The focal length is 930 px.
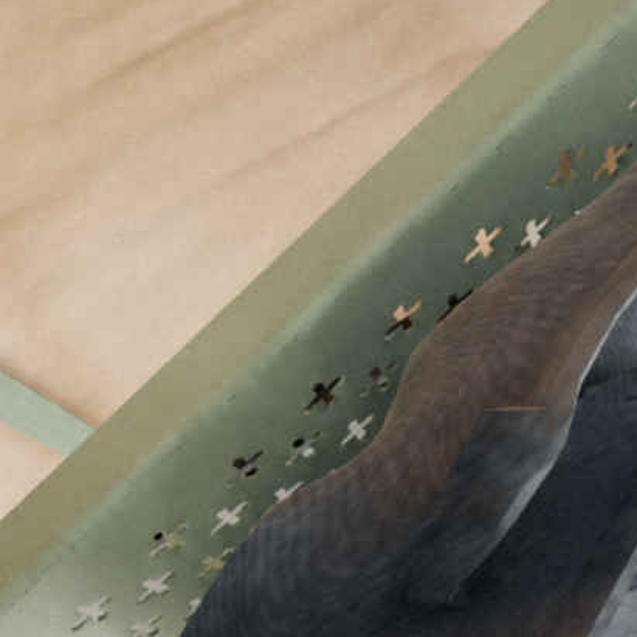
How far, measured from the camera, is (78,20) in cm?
24.7

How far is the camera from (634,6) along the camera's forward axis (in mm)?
126

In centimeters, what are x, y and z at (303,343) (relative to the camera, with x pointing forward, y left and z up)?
(12.5, 0.2, -0.3)

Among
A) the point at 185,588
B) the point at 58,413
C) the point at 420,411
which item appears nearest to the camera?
the point at 420,411

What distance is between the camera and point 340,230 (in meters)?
0.127

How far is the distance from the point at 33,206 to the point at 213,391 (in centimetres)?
17.1

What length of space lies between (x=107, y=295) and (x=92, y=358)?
0.091 feet

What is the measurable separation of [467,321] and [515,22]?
11.33 inches

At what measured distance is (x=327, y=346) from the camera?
0.425 ft

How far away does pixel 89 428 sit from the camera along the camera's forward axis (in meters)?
0.342

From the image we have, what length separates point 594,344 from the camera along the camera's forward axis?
7.9 cm

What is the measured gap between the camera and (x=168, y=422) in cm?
12.3

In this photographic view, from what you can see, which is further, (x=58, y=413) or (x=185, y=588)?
(x=58, y=413)

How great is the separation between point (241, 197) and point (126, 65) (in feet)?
0.237

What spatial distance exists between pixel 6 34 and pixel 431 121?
150 mm

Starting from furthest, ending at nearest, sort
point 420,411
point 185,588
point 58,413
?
point 58,413
point 185,588
point 420,411

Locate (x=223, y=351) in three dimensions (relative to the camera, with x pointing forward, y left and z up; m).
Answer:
(0.125, 0.013, -0.004)

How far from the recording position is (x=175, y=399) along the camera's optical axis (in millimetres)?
124

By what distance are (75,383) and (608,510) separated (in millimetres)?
260

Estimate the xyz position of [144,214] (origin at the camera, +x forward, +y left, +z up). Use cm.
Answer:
(30.1, 5.7, 3.4)

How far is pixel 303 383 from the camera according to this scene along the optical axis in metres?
0.132
